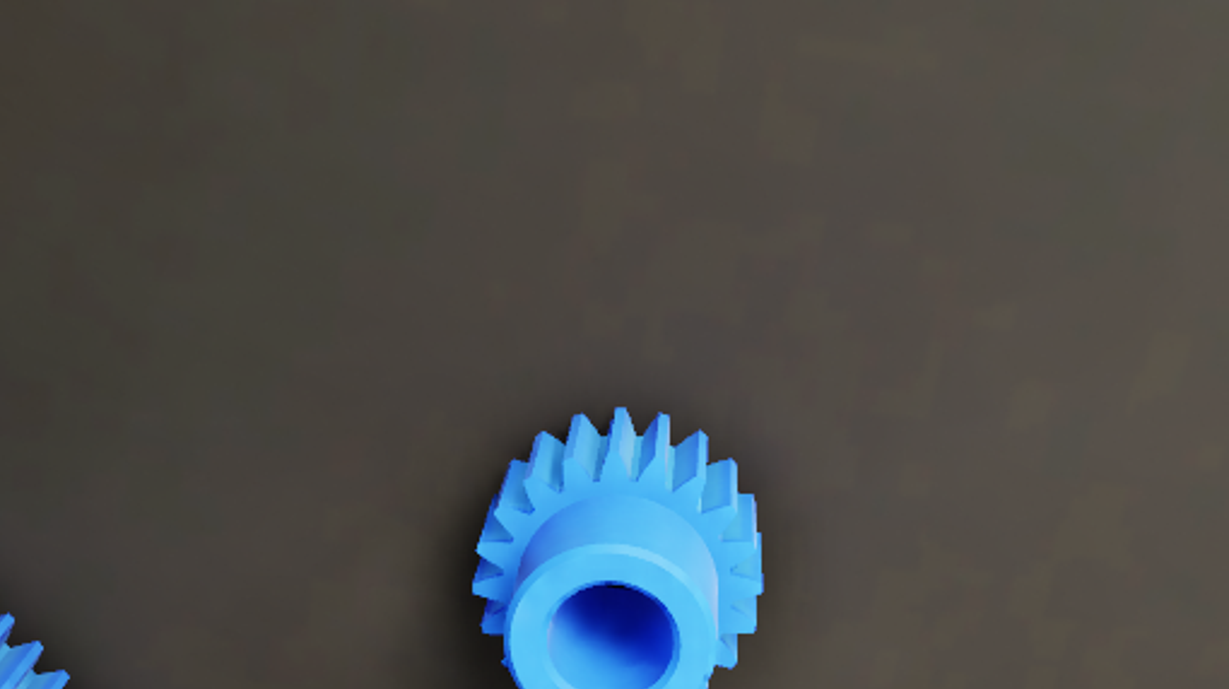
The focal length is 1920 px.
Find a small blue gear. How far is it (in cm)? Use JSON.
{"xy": [589, 685], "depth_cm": 14.1}
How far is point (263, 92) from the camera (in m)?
0.142
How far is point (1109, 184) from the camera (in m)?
0.145
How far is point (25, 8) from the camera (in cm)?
14.0
